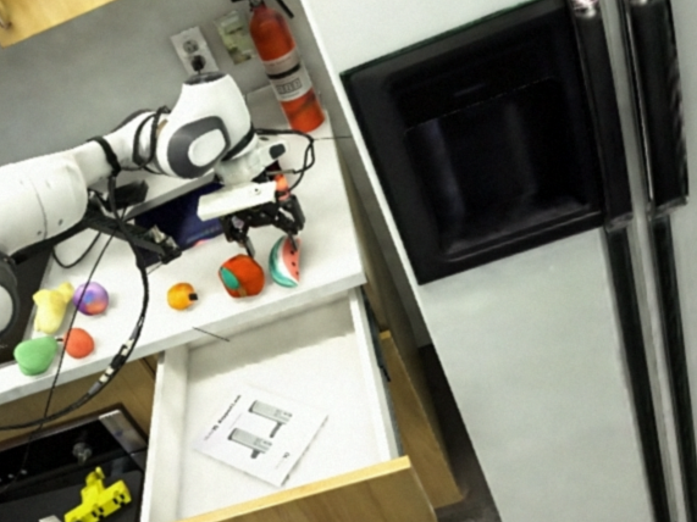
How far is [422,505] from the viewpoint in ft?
3.501

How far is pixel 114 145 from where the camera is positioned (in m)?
1.132

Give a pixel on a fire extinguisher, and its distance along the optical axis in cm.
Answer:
(289, 65), 159.0 cm

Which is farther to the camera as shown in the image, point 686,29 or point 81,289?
point 81,289

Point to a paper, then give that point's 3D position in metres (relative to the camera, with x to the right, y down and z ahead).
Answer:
[258, 444], at (-0.156, 0.313, 1.274)

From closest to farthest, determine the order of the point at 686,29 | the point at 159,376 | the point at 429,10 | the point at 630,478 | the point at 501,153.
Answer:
the point at 429,10
the point at 686,29
the point at 501,153
the point at 159,376
the point at 630,478

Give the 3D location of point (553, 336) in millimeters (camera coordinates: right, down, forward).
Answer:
(316, 116, 1202)

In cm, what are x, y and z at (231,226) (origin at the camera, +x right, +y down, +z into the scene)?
(-20.9, -6.2, 131.0)

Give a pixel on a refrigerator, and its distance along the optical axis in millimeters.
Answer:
[492, 259], 1088 millimeters

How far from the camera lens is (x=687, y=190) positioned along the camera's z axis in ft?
3.318

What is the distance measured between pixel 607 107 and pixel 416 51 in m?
0.237

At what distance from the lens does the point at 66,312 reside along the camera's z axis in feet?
4.835

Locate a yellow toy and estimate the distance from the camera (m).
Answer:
[53,310], 1.404 m

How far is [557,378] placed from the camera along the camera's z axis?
4.143ft

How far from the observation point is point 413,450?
1.632 meters

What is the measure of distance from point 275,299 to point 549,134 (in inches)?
20.86

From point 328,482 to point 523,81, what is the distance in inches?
22.91

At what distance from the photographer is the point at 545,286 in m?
1.136

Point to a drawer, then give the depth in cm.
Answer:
(361, 446), 121.1 cm

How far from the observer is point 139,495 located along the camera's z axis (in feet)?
4.102

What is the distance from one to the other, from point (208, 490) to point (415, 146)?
0.665 m

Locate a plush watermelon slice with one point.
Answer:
(277, 257)

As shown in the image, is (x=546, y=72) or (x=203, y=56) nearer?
(x=546, y=72)
